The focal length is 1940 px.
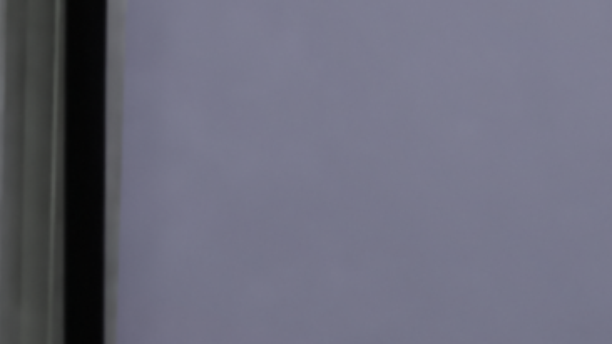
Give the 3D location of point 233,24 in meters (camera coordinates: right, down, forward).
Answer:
(-0.012, -0.025, 0.322)

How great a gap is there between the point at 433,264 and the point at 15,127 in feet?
0.345

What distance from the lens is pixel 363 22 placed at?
1.108ft

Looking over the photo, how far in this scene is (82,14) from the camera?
26.3cm

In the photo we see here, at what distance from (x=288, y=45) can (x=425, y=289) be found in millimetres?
57

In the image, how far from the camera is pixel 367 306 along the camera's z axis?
1.147 feet

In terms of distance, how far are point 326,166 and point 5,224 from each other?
0.076 m

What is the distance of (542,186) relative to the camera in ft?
1.209

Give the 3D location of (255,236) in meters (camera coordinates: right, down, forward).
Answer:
(-0.009, 0.011, 0.333)

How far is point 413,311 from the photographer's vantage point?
0.356 meters

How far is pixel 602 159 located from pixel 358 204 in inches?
2.29

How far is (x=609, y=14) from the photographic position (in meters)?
0.370

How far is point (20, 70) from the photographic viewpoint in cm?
27.6

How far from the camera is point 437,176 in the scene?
353 millimetres

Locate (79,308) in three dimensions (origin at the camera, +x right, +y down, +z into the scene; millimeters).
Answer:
(-32, 19, 271)

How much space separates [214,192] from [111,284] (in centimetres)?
4.9

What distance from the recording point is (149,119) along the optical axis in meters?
0.316

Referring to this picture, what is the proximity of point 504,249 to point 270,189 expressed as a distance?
2.19 inches
